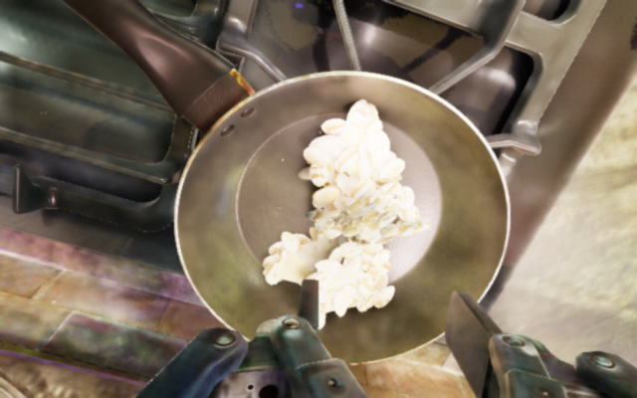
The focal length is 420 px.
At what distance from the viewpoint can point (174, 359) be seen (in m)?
0.099

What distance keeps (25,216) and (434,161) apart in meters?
0.342

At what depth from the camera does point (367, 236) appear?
24.0cm

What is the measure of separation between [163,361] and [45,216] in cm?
16.3

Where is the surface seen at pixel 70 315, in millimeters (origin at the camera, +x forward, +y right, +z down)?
(343, -205, 96)

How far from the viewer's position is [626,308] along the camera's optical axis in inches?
15.57

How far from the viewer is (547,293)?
0.389 metres

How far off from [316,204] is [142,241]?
0.598ft

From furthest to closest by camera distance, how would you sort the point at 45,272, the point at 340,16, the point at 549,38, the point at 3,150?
the point at 45,272
the point at 3,150
the point at 549,38
the point at 340,16

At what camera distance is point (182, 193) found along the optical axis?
0.242 m

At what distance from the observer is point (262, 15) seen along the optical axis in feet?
0.954

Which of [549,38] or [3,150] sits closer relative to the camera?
[549,38]

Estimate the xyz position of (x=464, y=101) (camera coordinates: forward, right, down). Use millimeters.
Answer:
(315, 110, -73)

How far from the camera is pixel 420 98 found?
225 millimetres

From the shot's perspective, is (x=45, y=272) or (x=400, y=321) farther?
(x=45, y=272)

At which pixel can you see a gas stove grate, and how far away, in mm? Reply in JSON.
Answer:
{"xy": [51, 196], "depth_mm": 320}

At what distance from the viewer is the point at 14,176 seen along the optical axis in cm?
28.5

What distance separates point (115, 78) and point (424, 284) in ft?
0.896
